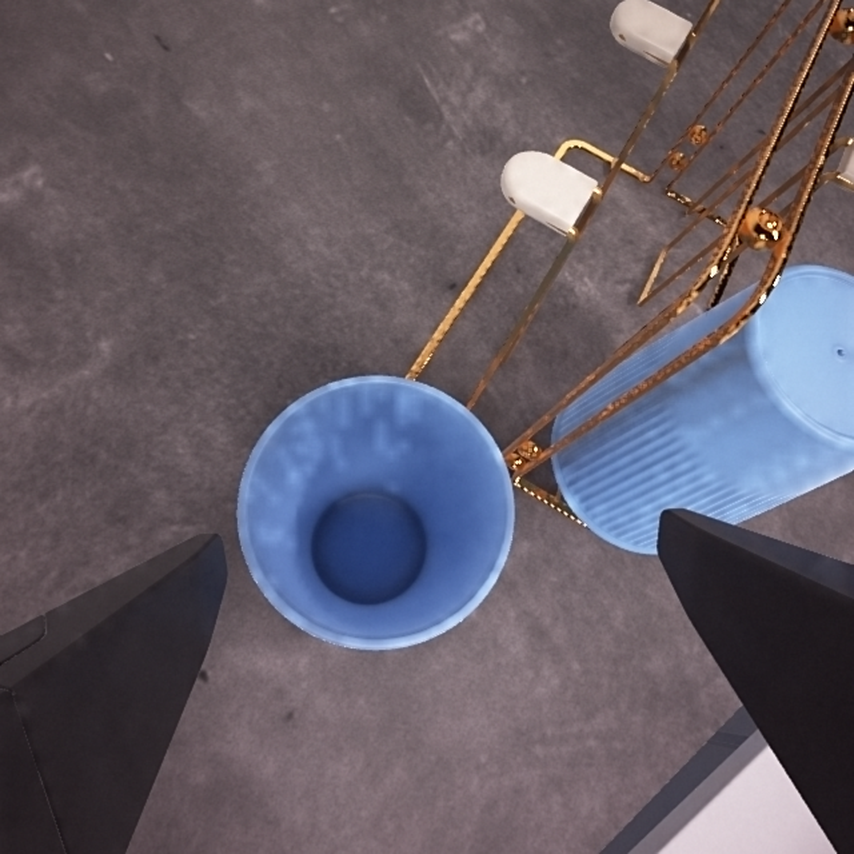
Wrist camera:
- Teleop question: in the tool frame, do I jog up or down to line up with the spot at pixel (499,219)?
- Up.
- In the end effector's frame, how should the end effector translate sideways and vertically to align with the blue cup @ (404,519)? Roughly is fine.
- Left 0.01 meters and down 0.07 meters.
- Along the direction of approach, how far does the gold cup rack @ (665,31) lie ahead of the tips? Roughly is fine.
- ~0.12 meters.
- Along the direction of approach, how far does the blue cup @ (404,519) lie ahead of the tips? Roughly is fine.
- ~0.15 meters.
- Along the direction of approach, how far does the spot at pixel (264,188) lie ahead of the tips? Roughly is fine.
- ~0.26 meters.
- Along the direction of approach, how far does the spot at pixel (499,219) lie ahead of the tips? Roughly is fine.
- ~0.27 meters.
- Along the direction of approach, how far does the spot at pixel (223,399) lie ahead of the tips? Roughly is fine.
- ~0.18 meters.
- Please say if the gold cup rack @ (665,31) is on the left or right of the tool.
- Right.
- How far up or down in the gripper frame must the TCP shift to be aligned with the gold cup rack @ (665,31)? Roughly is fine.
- Up 0.13 meters.
